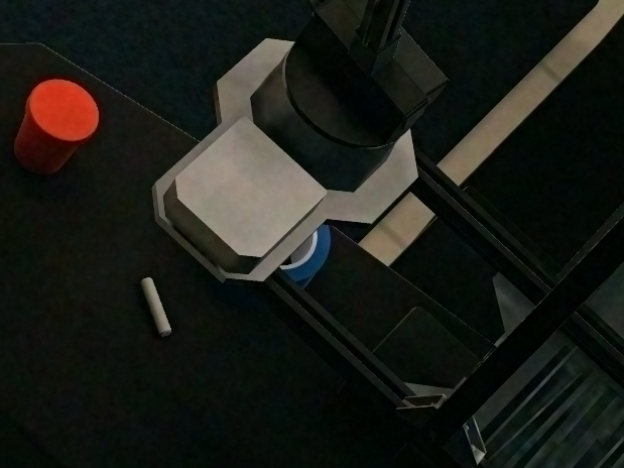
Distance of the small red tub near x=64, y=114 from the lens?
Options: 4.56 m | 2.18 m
2.18 m
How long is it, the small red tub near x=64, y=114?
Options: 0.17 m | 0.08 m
0.08 m
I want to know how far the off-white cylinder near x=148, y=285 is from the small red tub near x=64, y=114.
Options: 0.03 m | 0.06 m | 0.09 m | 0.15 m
0.15 m
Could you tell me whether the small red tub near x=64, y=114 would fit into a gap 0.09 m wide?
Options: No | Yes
Yes
